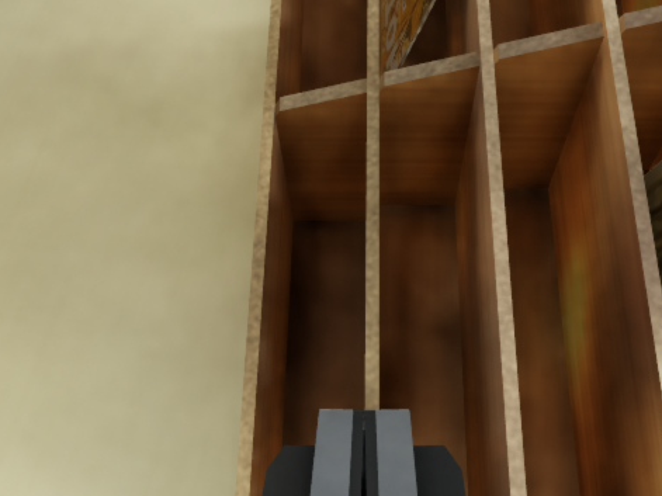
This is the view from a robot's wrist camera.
what depth is point (x=110, y=481) at
1: 388 millimetres
2: 242 millimetres
3: 623 millimetres
2

Which object has the greater depth, point (x=565, y=382) or point (x=214, y=443)?
1: point (x=214, y=443)
2: point (x=565, y=382)
1

Which is farther away in this picture, point (x=85, y=361) or point (x=510, y=381)?
1: point (x=85, y=361)
2: point (x=510, y=381)
1

